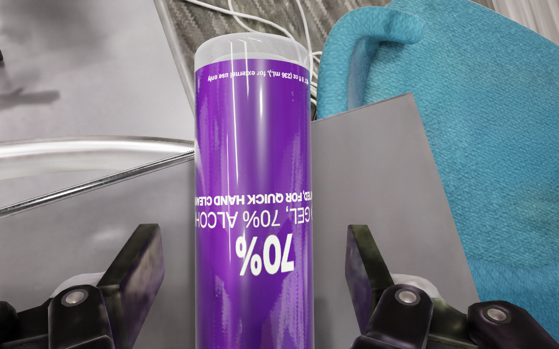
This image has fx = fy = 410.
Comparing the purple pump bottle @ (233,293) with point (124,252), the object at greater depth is the purple pump bottle @ (233,293).
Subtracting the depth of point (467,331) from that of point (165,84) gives 93 centimeters.
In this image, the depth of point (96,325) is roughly 9 centimeters.
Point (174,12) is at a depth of 103 centimeters.
